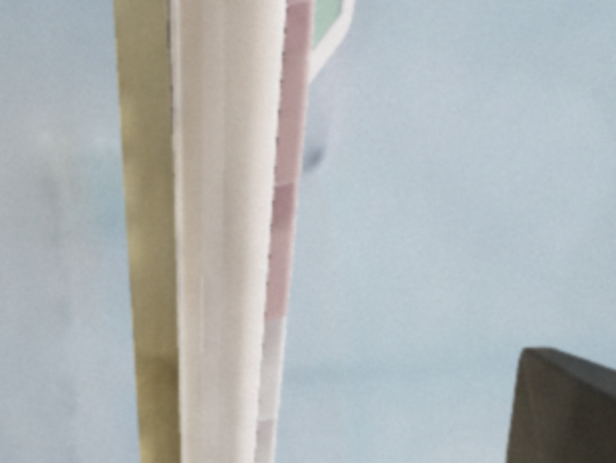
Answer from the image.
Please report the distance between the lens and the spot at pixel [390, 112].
11.4 in.

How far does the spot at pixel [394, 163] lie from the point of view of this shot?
11.5 in.

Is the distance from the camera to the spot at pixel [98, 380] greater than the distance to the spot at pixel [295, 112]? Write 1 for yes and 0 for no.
1

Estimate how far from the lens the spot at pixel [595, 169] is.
12.0 in.

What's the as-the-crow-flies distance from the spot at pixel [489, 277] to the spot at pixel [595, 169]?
1.6 in.

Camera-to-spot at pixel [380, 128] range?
11.4 in.

